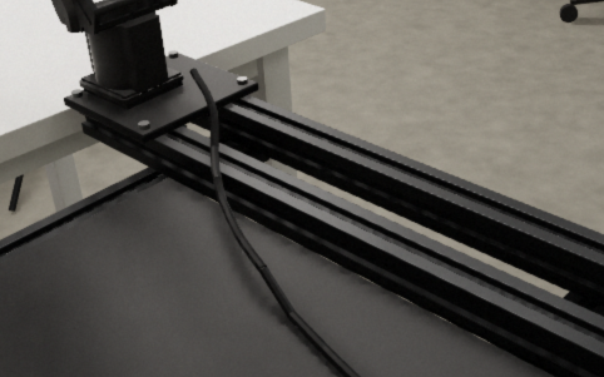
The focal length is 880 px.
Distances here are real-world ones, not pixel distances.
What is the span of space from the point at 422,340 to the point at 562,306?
81 mm

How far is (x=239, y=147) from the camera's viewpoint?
2.447ft

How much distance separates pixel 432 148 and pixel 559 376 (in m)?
1.74

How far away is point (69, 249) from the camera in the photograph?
0.61 metres

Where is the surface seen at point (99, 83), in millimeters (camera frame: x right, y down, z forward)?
(-167, -87, 733)

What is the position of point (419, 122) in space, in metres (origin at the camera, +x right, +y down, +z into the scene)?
(0.310, -0.175, 2.332)

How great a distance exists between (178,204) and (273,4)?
1.276 feet

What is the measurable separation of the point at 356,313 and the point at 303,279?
1.91 inches

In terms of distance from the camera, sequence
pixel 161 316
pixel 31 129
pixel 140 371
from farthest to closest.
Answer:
1. pixel 31 129
2. pixel 161 316
3. pixel 140 371

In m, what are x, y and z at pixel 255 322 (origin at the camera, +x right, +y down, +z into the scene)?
(-0.028, 0.082, 0.535)

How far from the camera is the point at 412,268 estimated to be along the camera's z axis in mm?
537

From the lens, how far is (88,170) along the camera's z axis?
2.21 meters

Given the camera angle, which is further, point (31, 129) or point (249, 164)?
point (31, 129)

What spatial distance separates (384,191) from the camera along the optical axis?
64.4 centimetres

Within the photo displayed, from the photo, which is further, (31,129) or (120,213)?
(31,129)

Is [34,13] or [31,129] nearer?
[31,129]

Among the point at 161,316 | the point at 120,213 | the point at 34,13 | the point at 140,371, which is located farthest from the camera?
the point at 34,13

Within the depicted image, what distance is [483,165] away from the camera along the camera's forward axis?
2.12 m

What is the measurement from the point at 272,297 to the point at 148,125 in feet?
0.68

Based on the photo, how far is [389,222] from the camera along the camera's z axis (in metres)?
0.58

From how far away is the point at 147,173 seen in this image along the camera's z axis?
710mm

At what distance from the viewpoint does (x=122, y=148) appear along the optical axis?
73.7 cm

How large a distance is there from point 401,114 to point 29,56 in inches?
62.45
